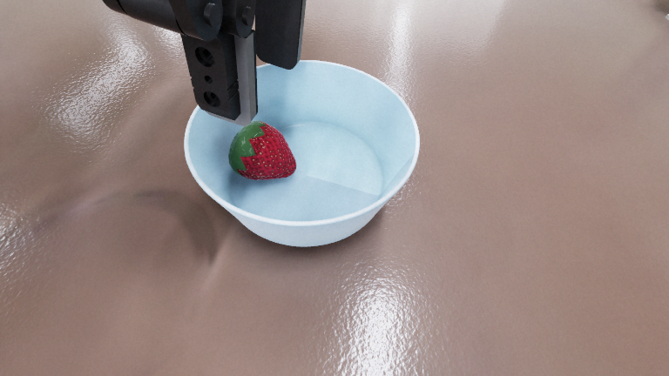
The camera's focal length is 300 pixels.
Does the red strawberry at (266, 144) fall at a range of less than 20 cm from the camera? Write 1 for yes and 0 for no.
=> 1
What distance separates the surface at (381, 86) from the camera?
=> about 17.8 cm
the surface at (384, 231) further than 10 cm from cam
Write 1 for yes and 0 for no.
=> 1
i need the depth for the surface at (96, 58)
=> about 25.8 cm
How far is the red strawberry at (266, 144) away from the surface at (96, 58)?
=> about 21.4 cm
